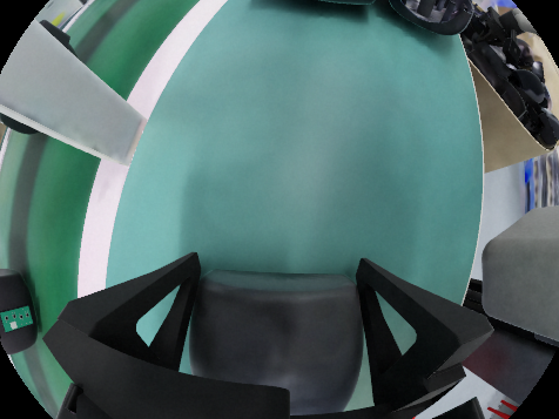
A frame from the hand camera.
What distance is the surface at column 133, row 124 from the camera at? Reply in plain English. The depth is 5.0 inches.
Measure the straight-line distance from the surface at column 419, row 211 to the surface at column 364, row 394. Reply in plain English. Looks like 6.2 inches.
Now find how far the surface at column 200, row 317 is from the surface at column 133, row 124. Reply in plain English. 5.5 inches
